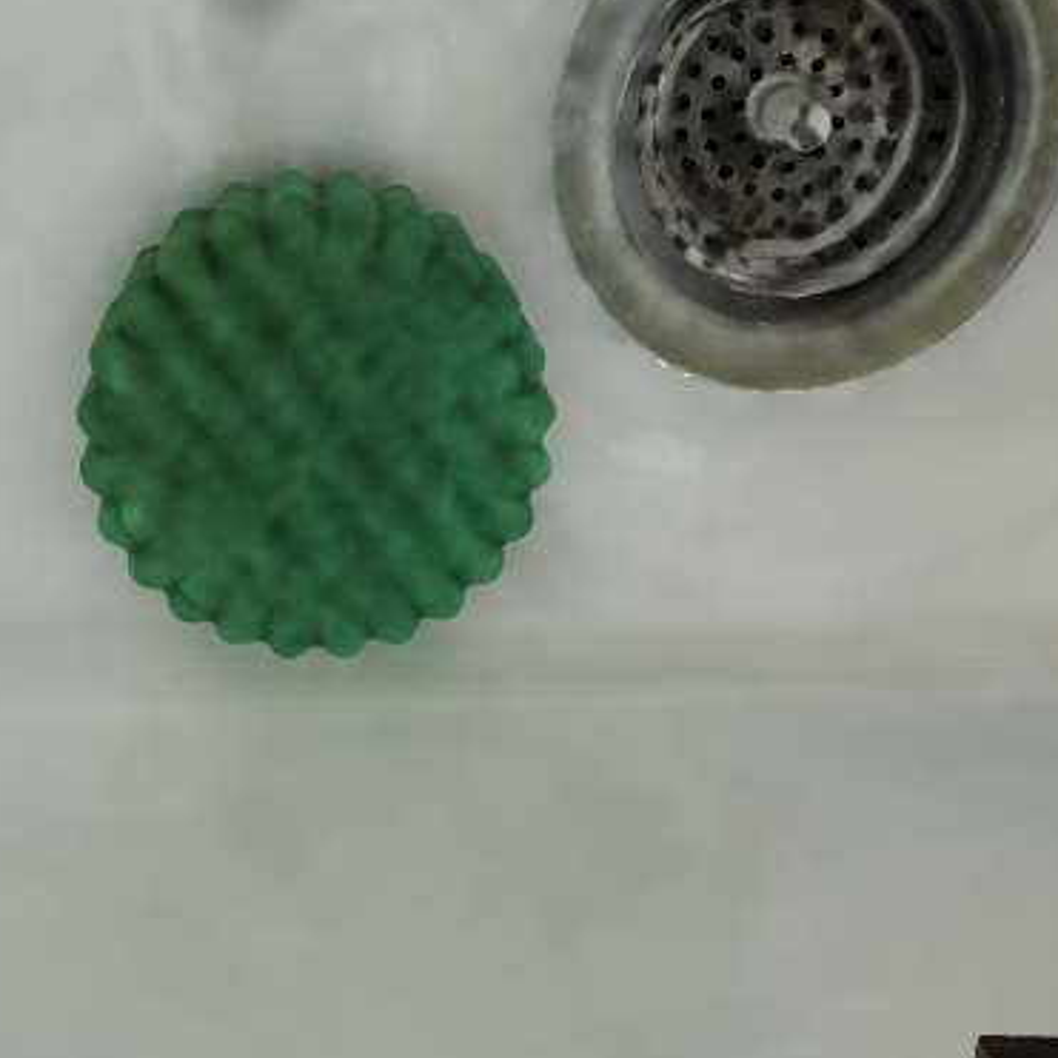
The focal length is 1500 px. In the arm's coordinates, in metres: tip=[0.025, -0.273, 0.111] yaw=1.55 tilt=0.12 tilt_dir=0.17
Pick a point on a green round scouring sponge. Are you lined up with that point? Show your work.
Green round scouring sponge: at (309, 377)
Where the gripper would land: (341, 331)
Gap right in the picture ≈ -0.006 m
Gap up in the picture ≈ -0.009 m
Picture right, in the arm's axes = (cos(yaw), sin(yaw)) = (cos(1.55), sin(1.55)) = (0.021, 1.000)
Picture up, in the arm's axes = (-sin(yaw), cos(yaw)) = (-1.000, 0.021)
Move = gap right × picture right + gap up × picture up = -0.006 × (0.021, 1.000) + (-0.009) × (-1.000, 0.021) = (0.009, -0.006) m
Goal = tip + move = (0.025, -0.273) + (0.009, -0.006) = (0.034, -0.279) m
Length of the move = √(0.009² + (-0.006)²) = 0.011 m
Lined up (within 0.02 m)? 0.011 < 0.02, so yes
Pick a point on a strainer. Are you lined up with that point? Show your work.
Strainer: at (765, 86)
Where the gripper would land: (341, 331)
Gap right in the picture ≈ 0.099 m
Gap up in the picture ≈ 0.034 m
Picture right, in the arm's axes = (cos(yaw), sin(yaw)) = (cos(1.55), sin(1.55)) = (0.021, 1.000)
Picture up, in the arm's axes = (-sin(yaw), cos(yaw)) = (-1.000, 0.021)
Move = gap right × picture right + gap up × picture up = 0.099 × (0.021, 1.000) + 0.034 × (-1.000, 0.021) = (-0.032, 0.100) m
Goal = tip + move = (0.025, -0.273) + (-0.032, 0.100) = (-0.007, -0.173) m
Length of the move = √((-0.032)² + 0.100²) = 0.105 m
Lined up (within 0.02 m)? 0.105 ≥ 0.02, so no
